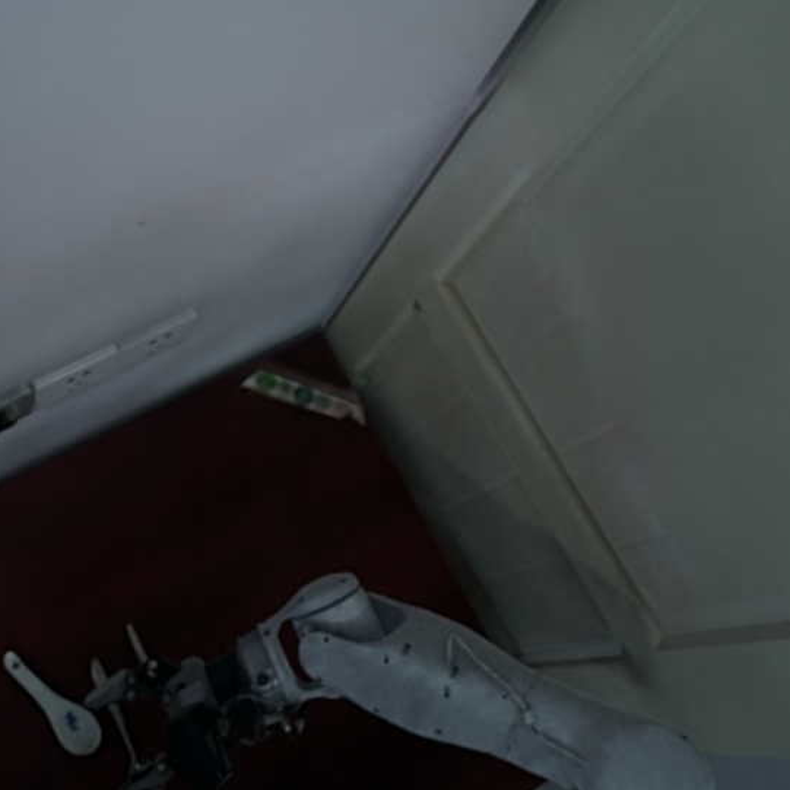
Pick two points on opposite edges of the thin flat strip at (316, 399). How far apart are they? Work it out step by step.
Physical size ≈ 15.6 cm
Edges: (248, 379), (363, 413)
Apparent size = √((363 − 248)² + (413 − 379)²) = 120 px
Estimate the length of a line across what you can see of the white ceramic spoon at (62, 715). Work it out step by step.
Physical size ≈ 14.5 cm
Edges: (4, 657), (96, 749)
Apparent size = √((96 − 4)² + (749 − 657)²) = 130 px
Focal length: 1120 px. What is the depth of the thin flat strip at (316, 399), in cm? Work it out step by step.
Distance = focal length × physical size / apparent size = 1120 × 15.6 / 120 = 145.6 cm
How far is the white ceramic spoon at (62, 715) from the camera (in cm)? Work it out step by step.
Distance = focal length × physical size / apparent size = 1120 × 14.5 / 130 = 124.9 cm
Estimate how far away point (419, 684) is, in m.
1.00
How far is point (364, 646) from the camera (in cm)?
102.2
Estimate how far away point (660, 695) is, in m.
1.13
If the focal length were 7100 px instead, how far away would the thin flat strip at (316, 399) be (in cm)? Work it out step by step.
Distance = focal length × physical size / apparent size = 7100 × 15.6 / 120 = 923.0 cm
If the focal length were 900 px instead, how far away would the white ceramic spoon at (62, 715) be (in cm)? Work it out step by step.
Distance = focal length × physical size / apparent size = 900 × 14.5 / 130 = 100.4 cm
